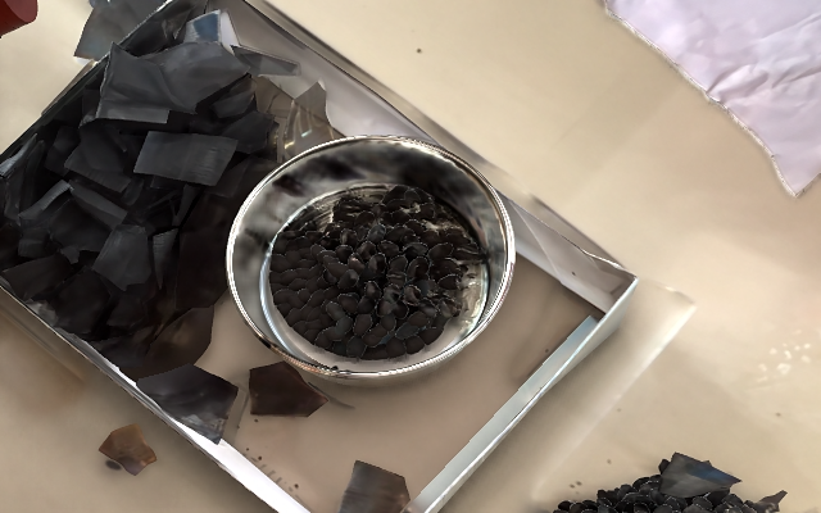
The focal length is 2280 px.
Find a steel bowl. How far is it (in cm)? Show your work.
Position in the image: (249, 252)
Edges: (248, 196), (492, 318)
Size in the image = sqrt((492 - 248)^2 + (318 - 196)^2) = 273 px
Real size ≈ 21.2 cm
Depth = focal length * real size / size in the image = 2280 * 21.2 / 273 = 177.1 cm
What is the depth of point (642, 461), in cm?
165.3
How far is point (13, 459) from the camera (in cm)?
167.9
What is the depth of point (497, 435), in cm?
166.5
